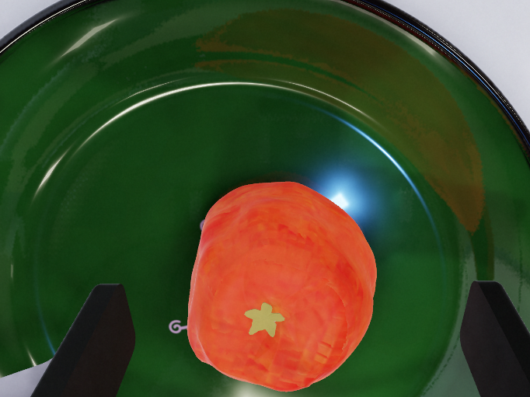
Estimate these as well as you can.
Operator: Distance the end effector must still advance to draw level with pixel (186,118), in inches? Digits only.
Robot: 2.2
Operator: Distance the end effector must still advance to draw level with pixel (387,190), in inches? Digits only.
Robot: 1.9
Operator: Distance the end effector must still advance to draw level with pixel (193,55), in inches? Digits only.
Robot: 2.1
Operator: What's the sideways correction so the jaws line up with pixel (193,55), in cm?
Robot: left by 3.4
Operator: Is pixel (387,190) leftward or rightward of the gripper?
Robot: right
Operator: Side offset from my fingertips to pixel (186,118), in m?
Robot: left by 0.039
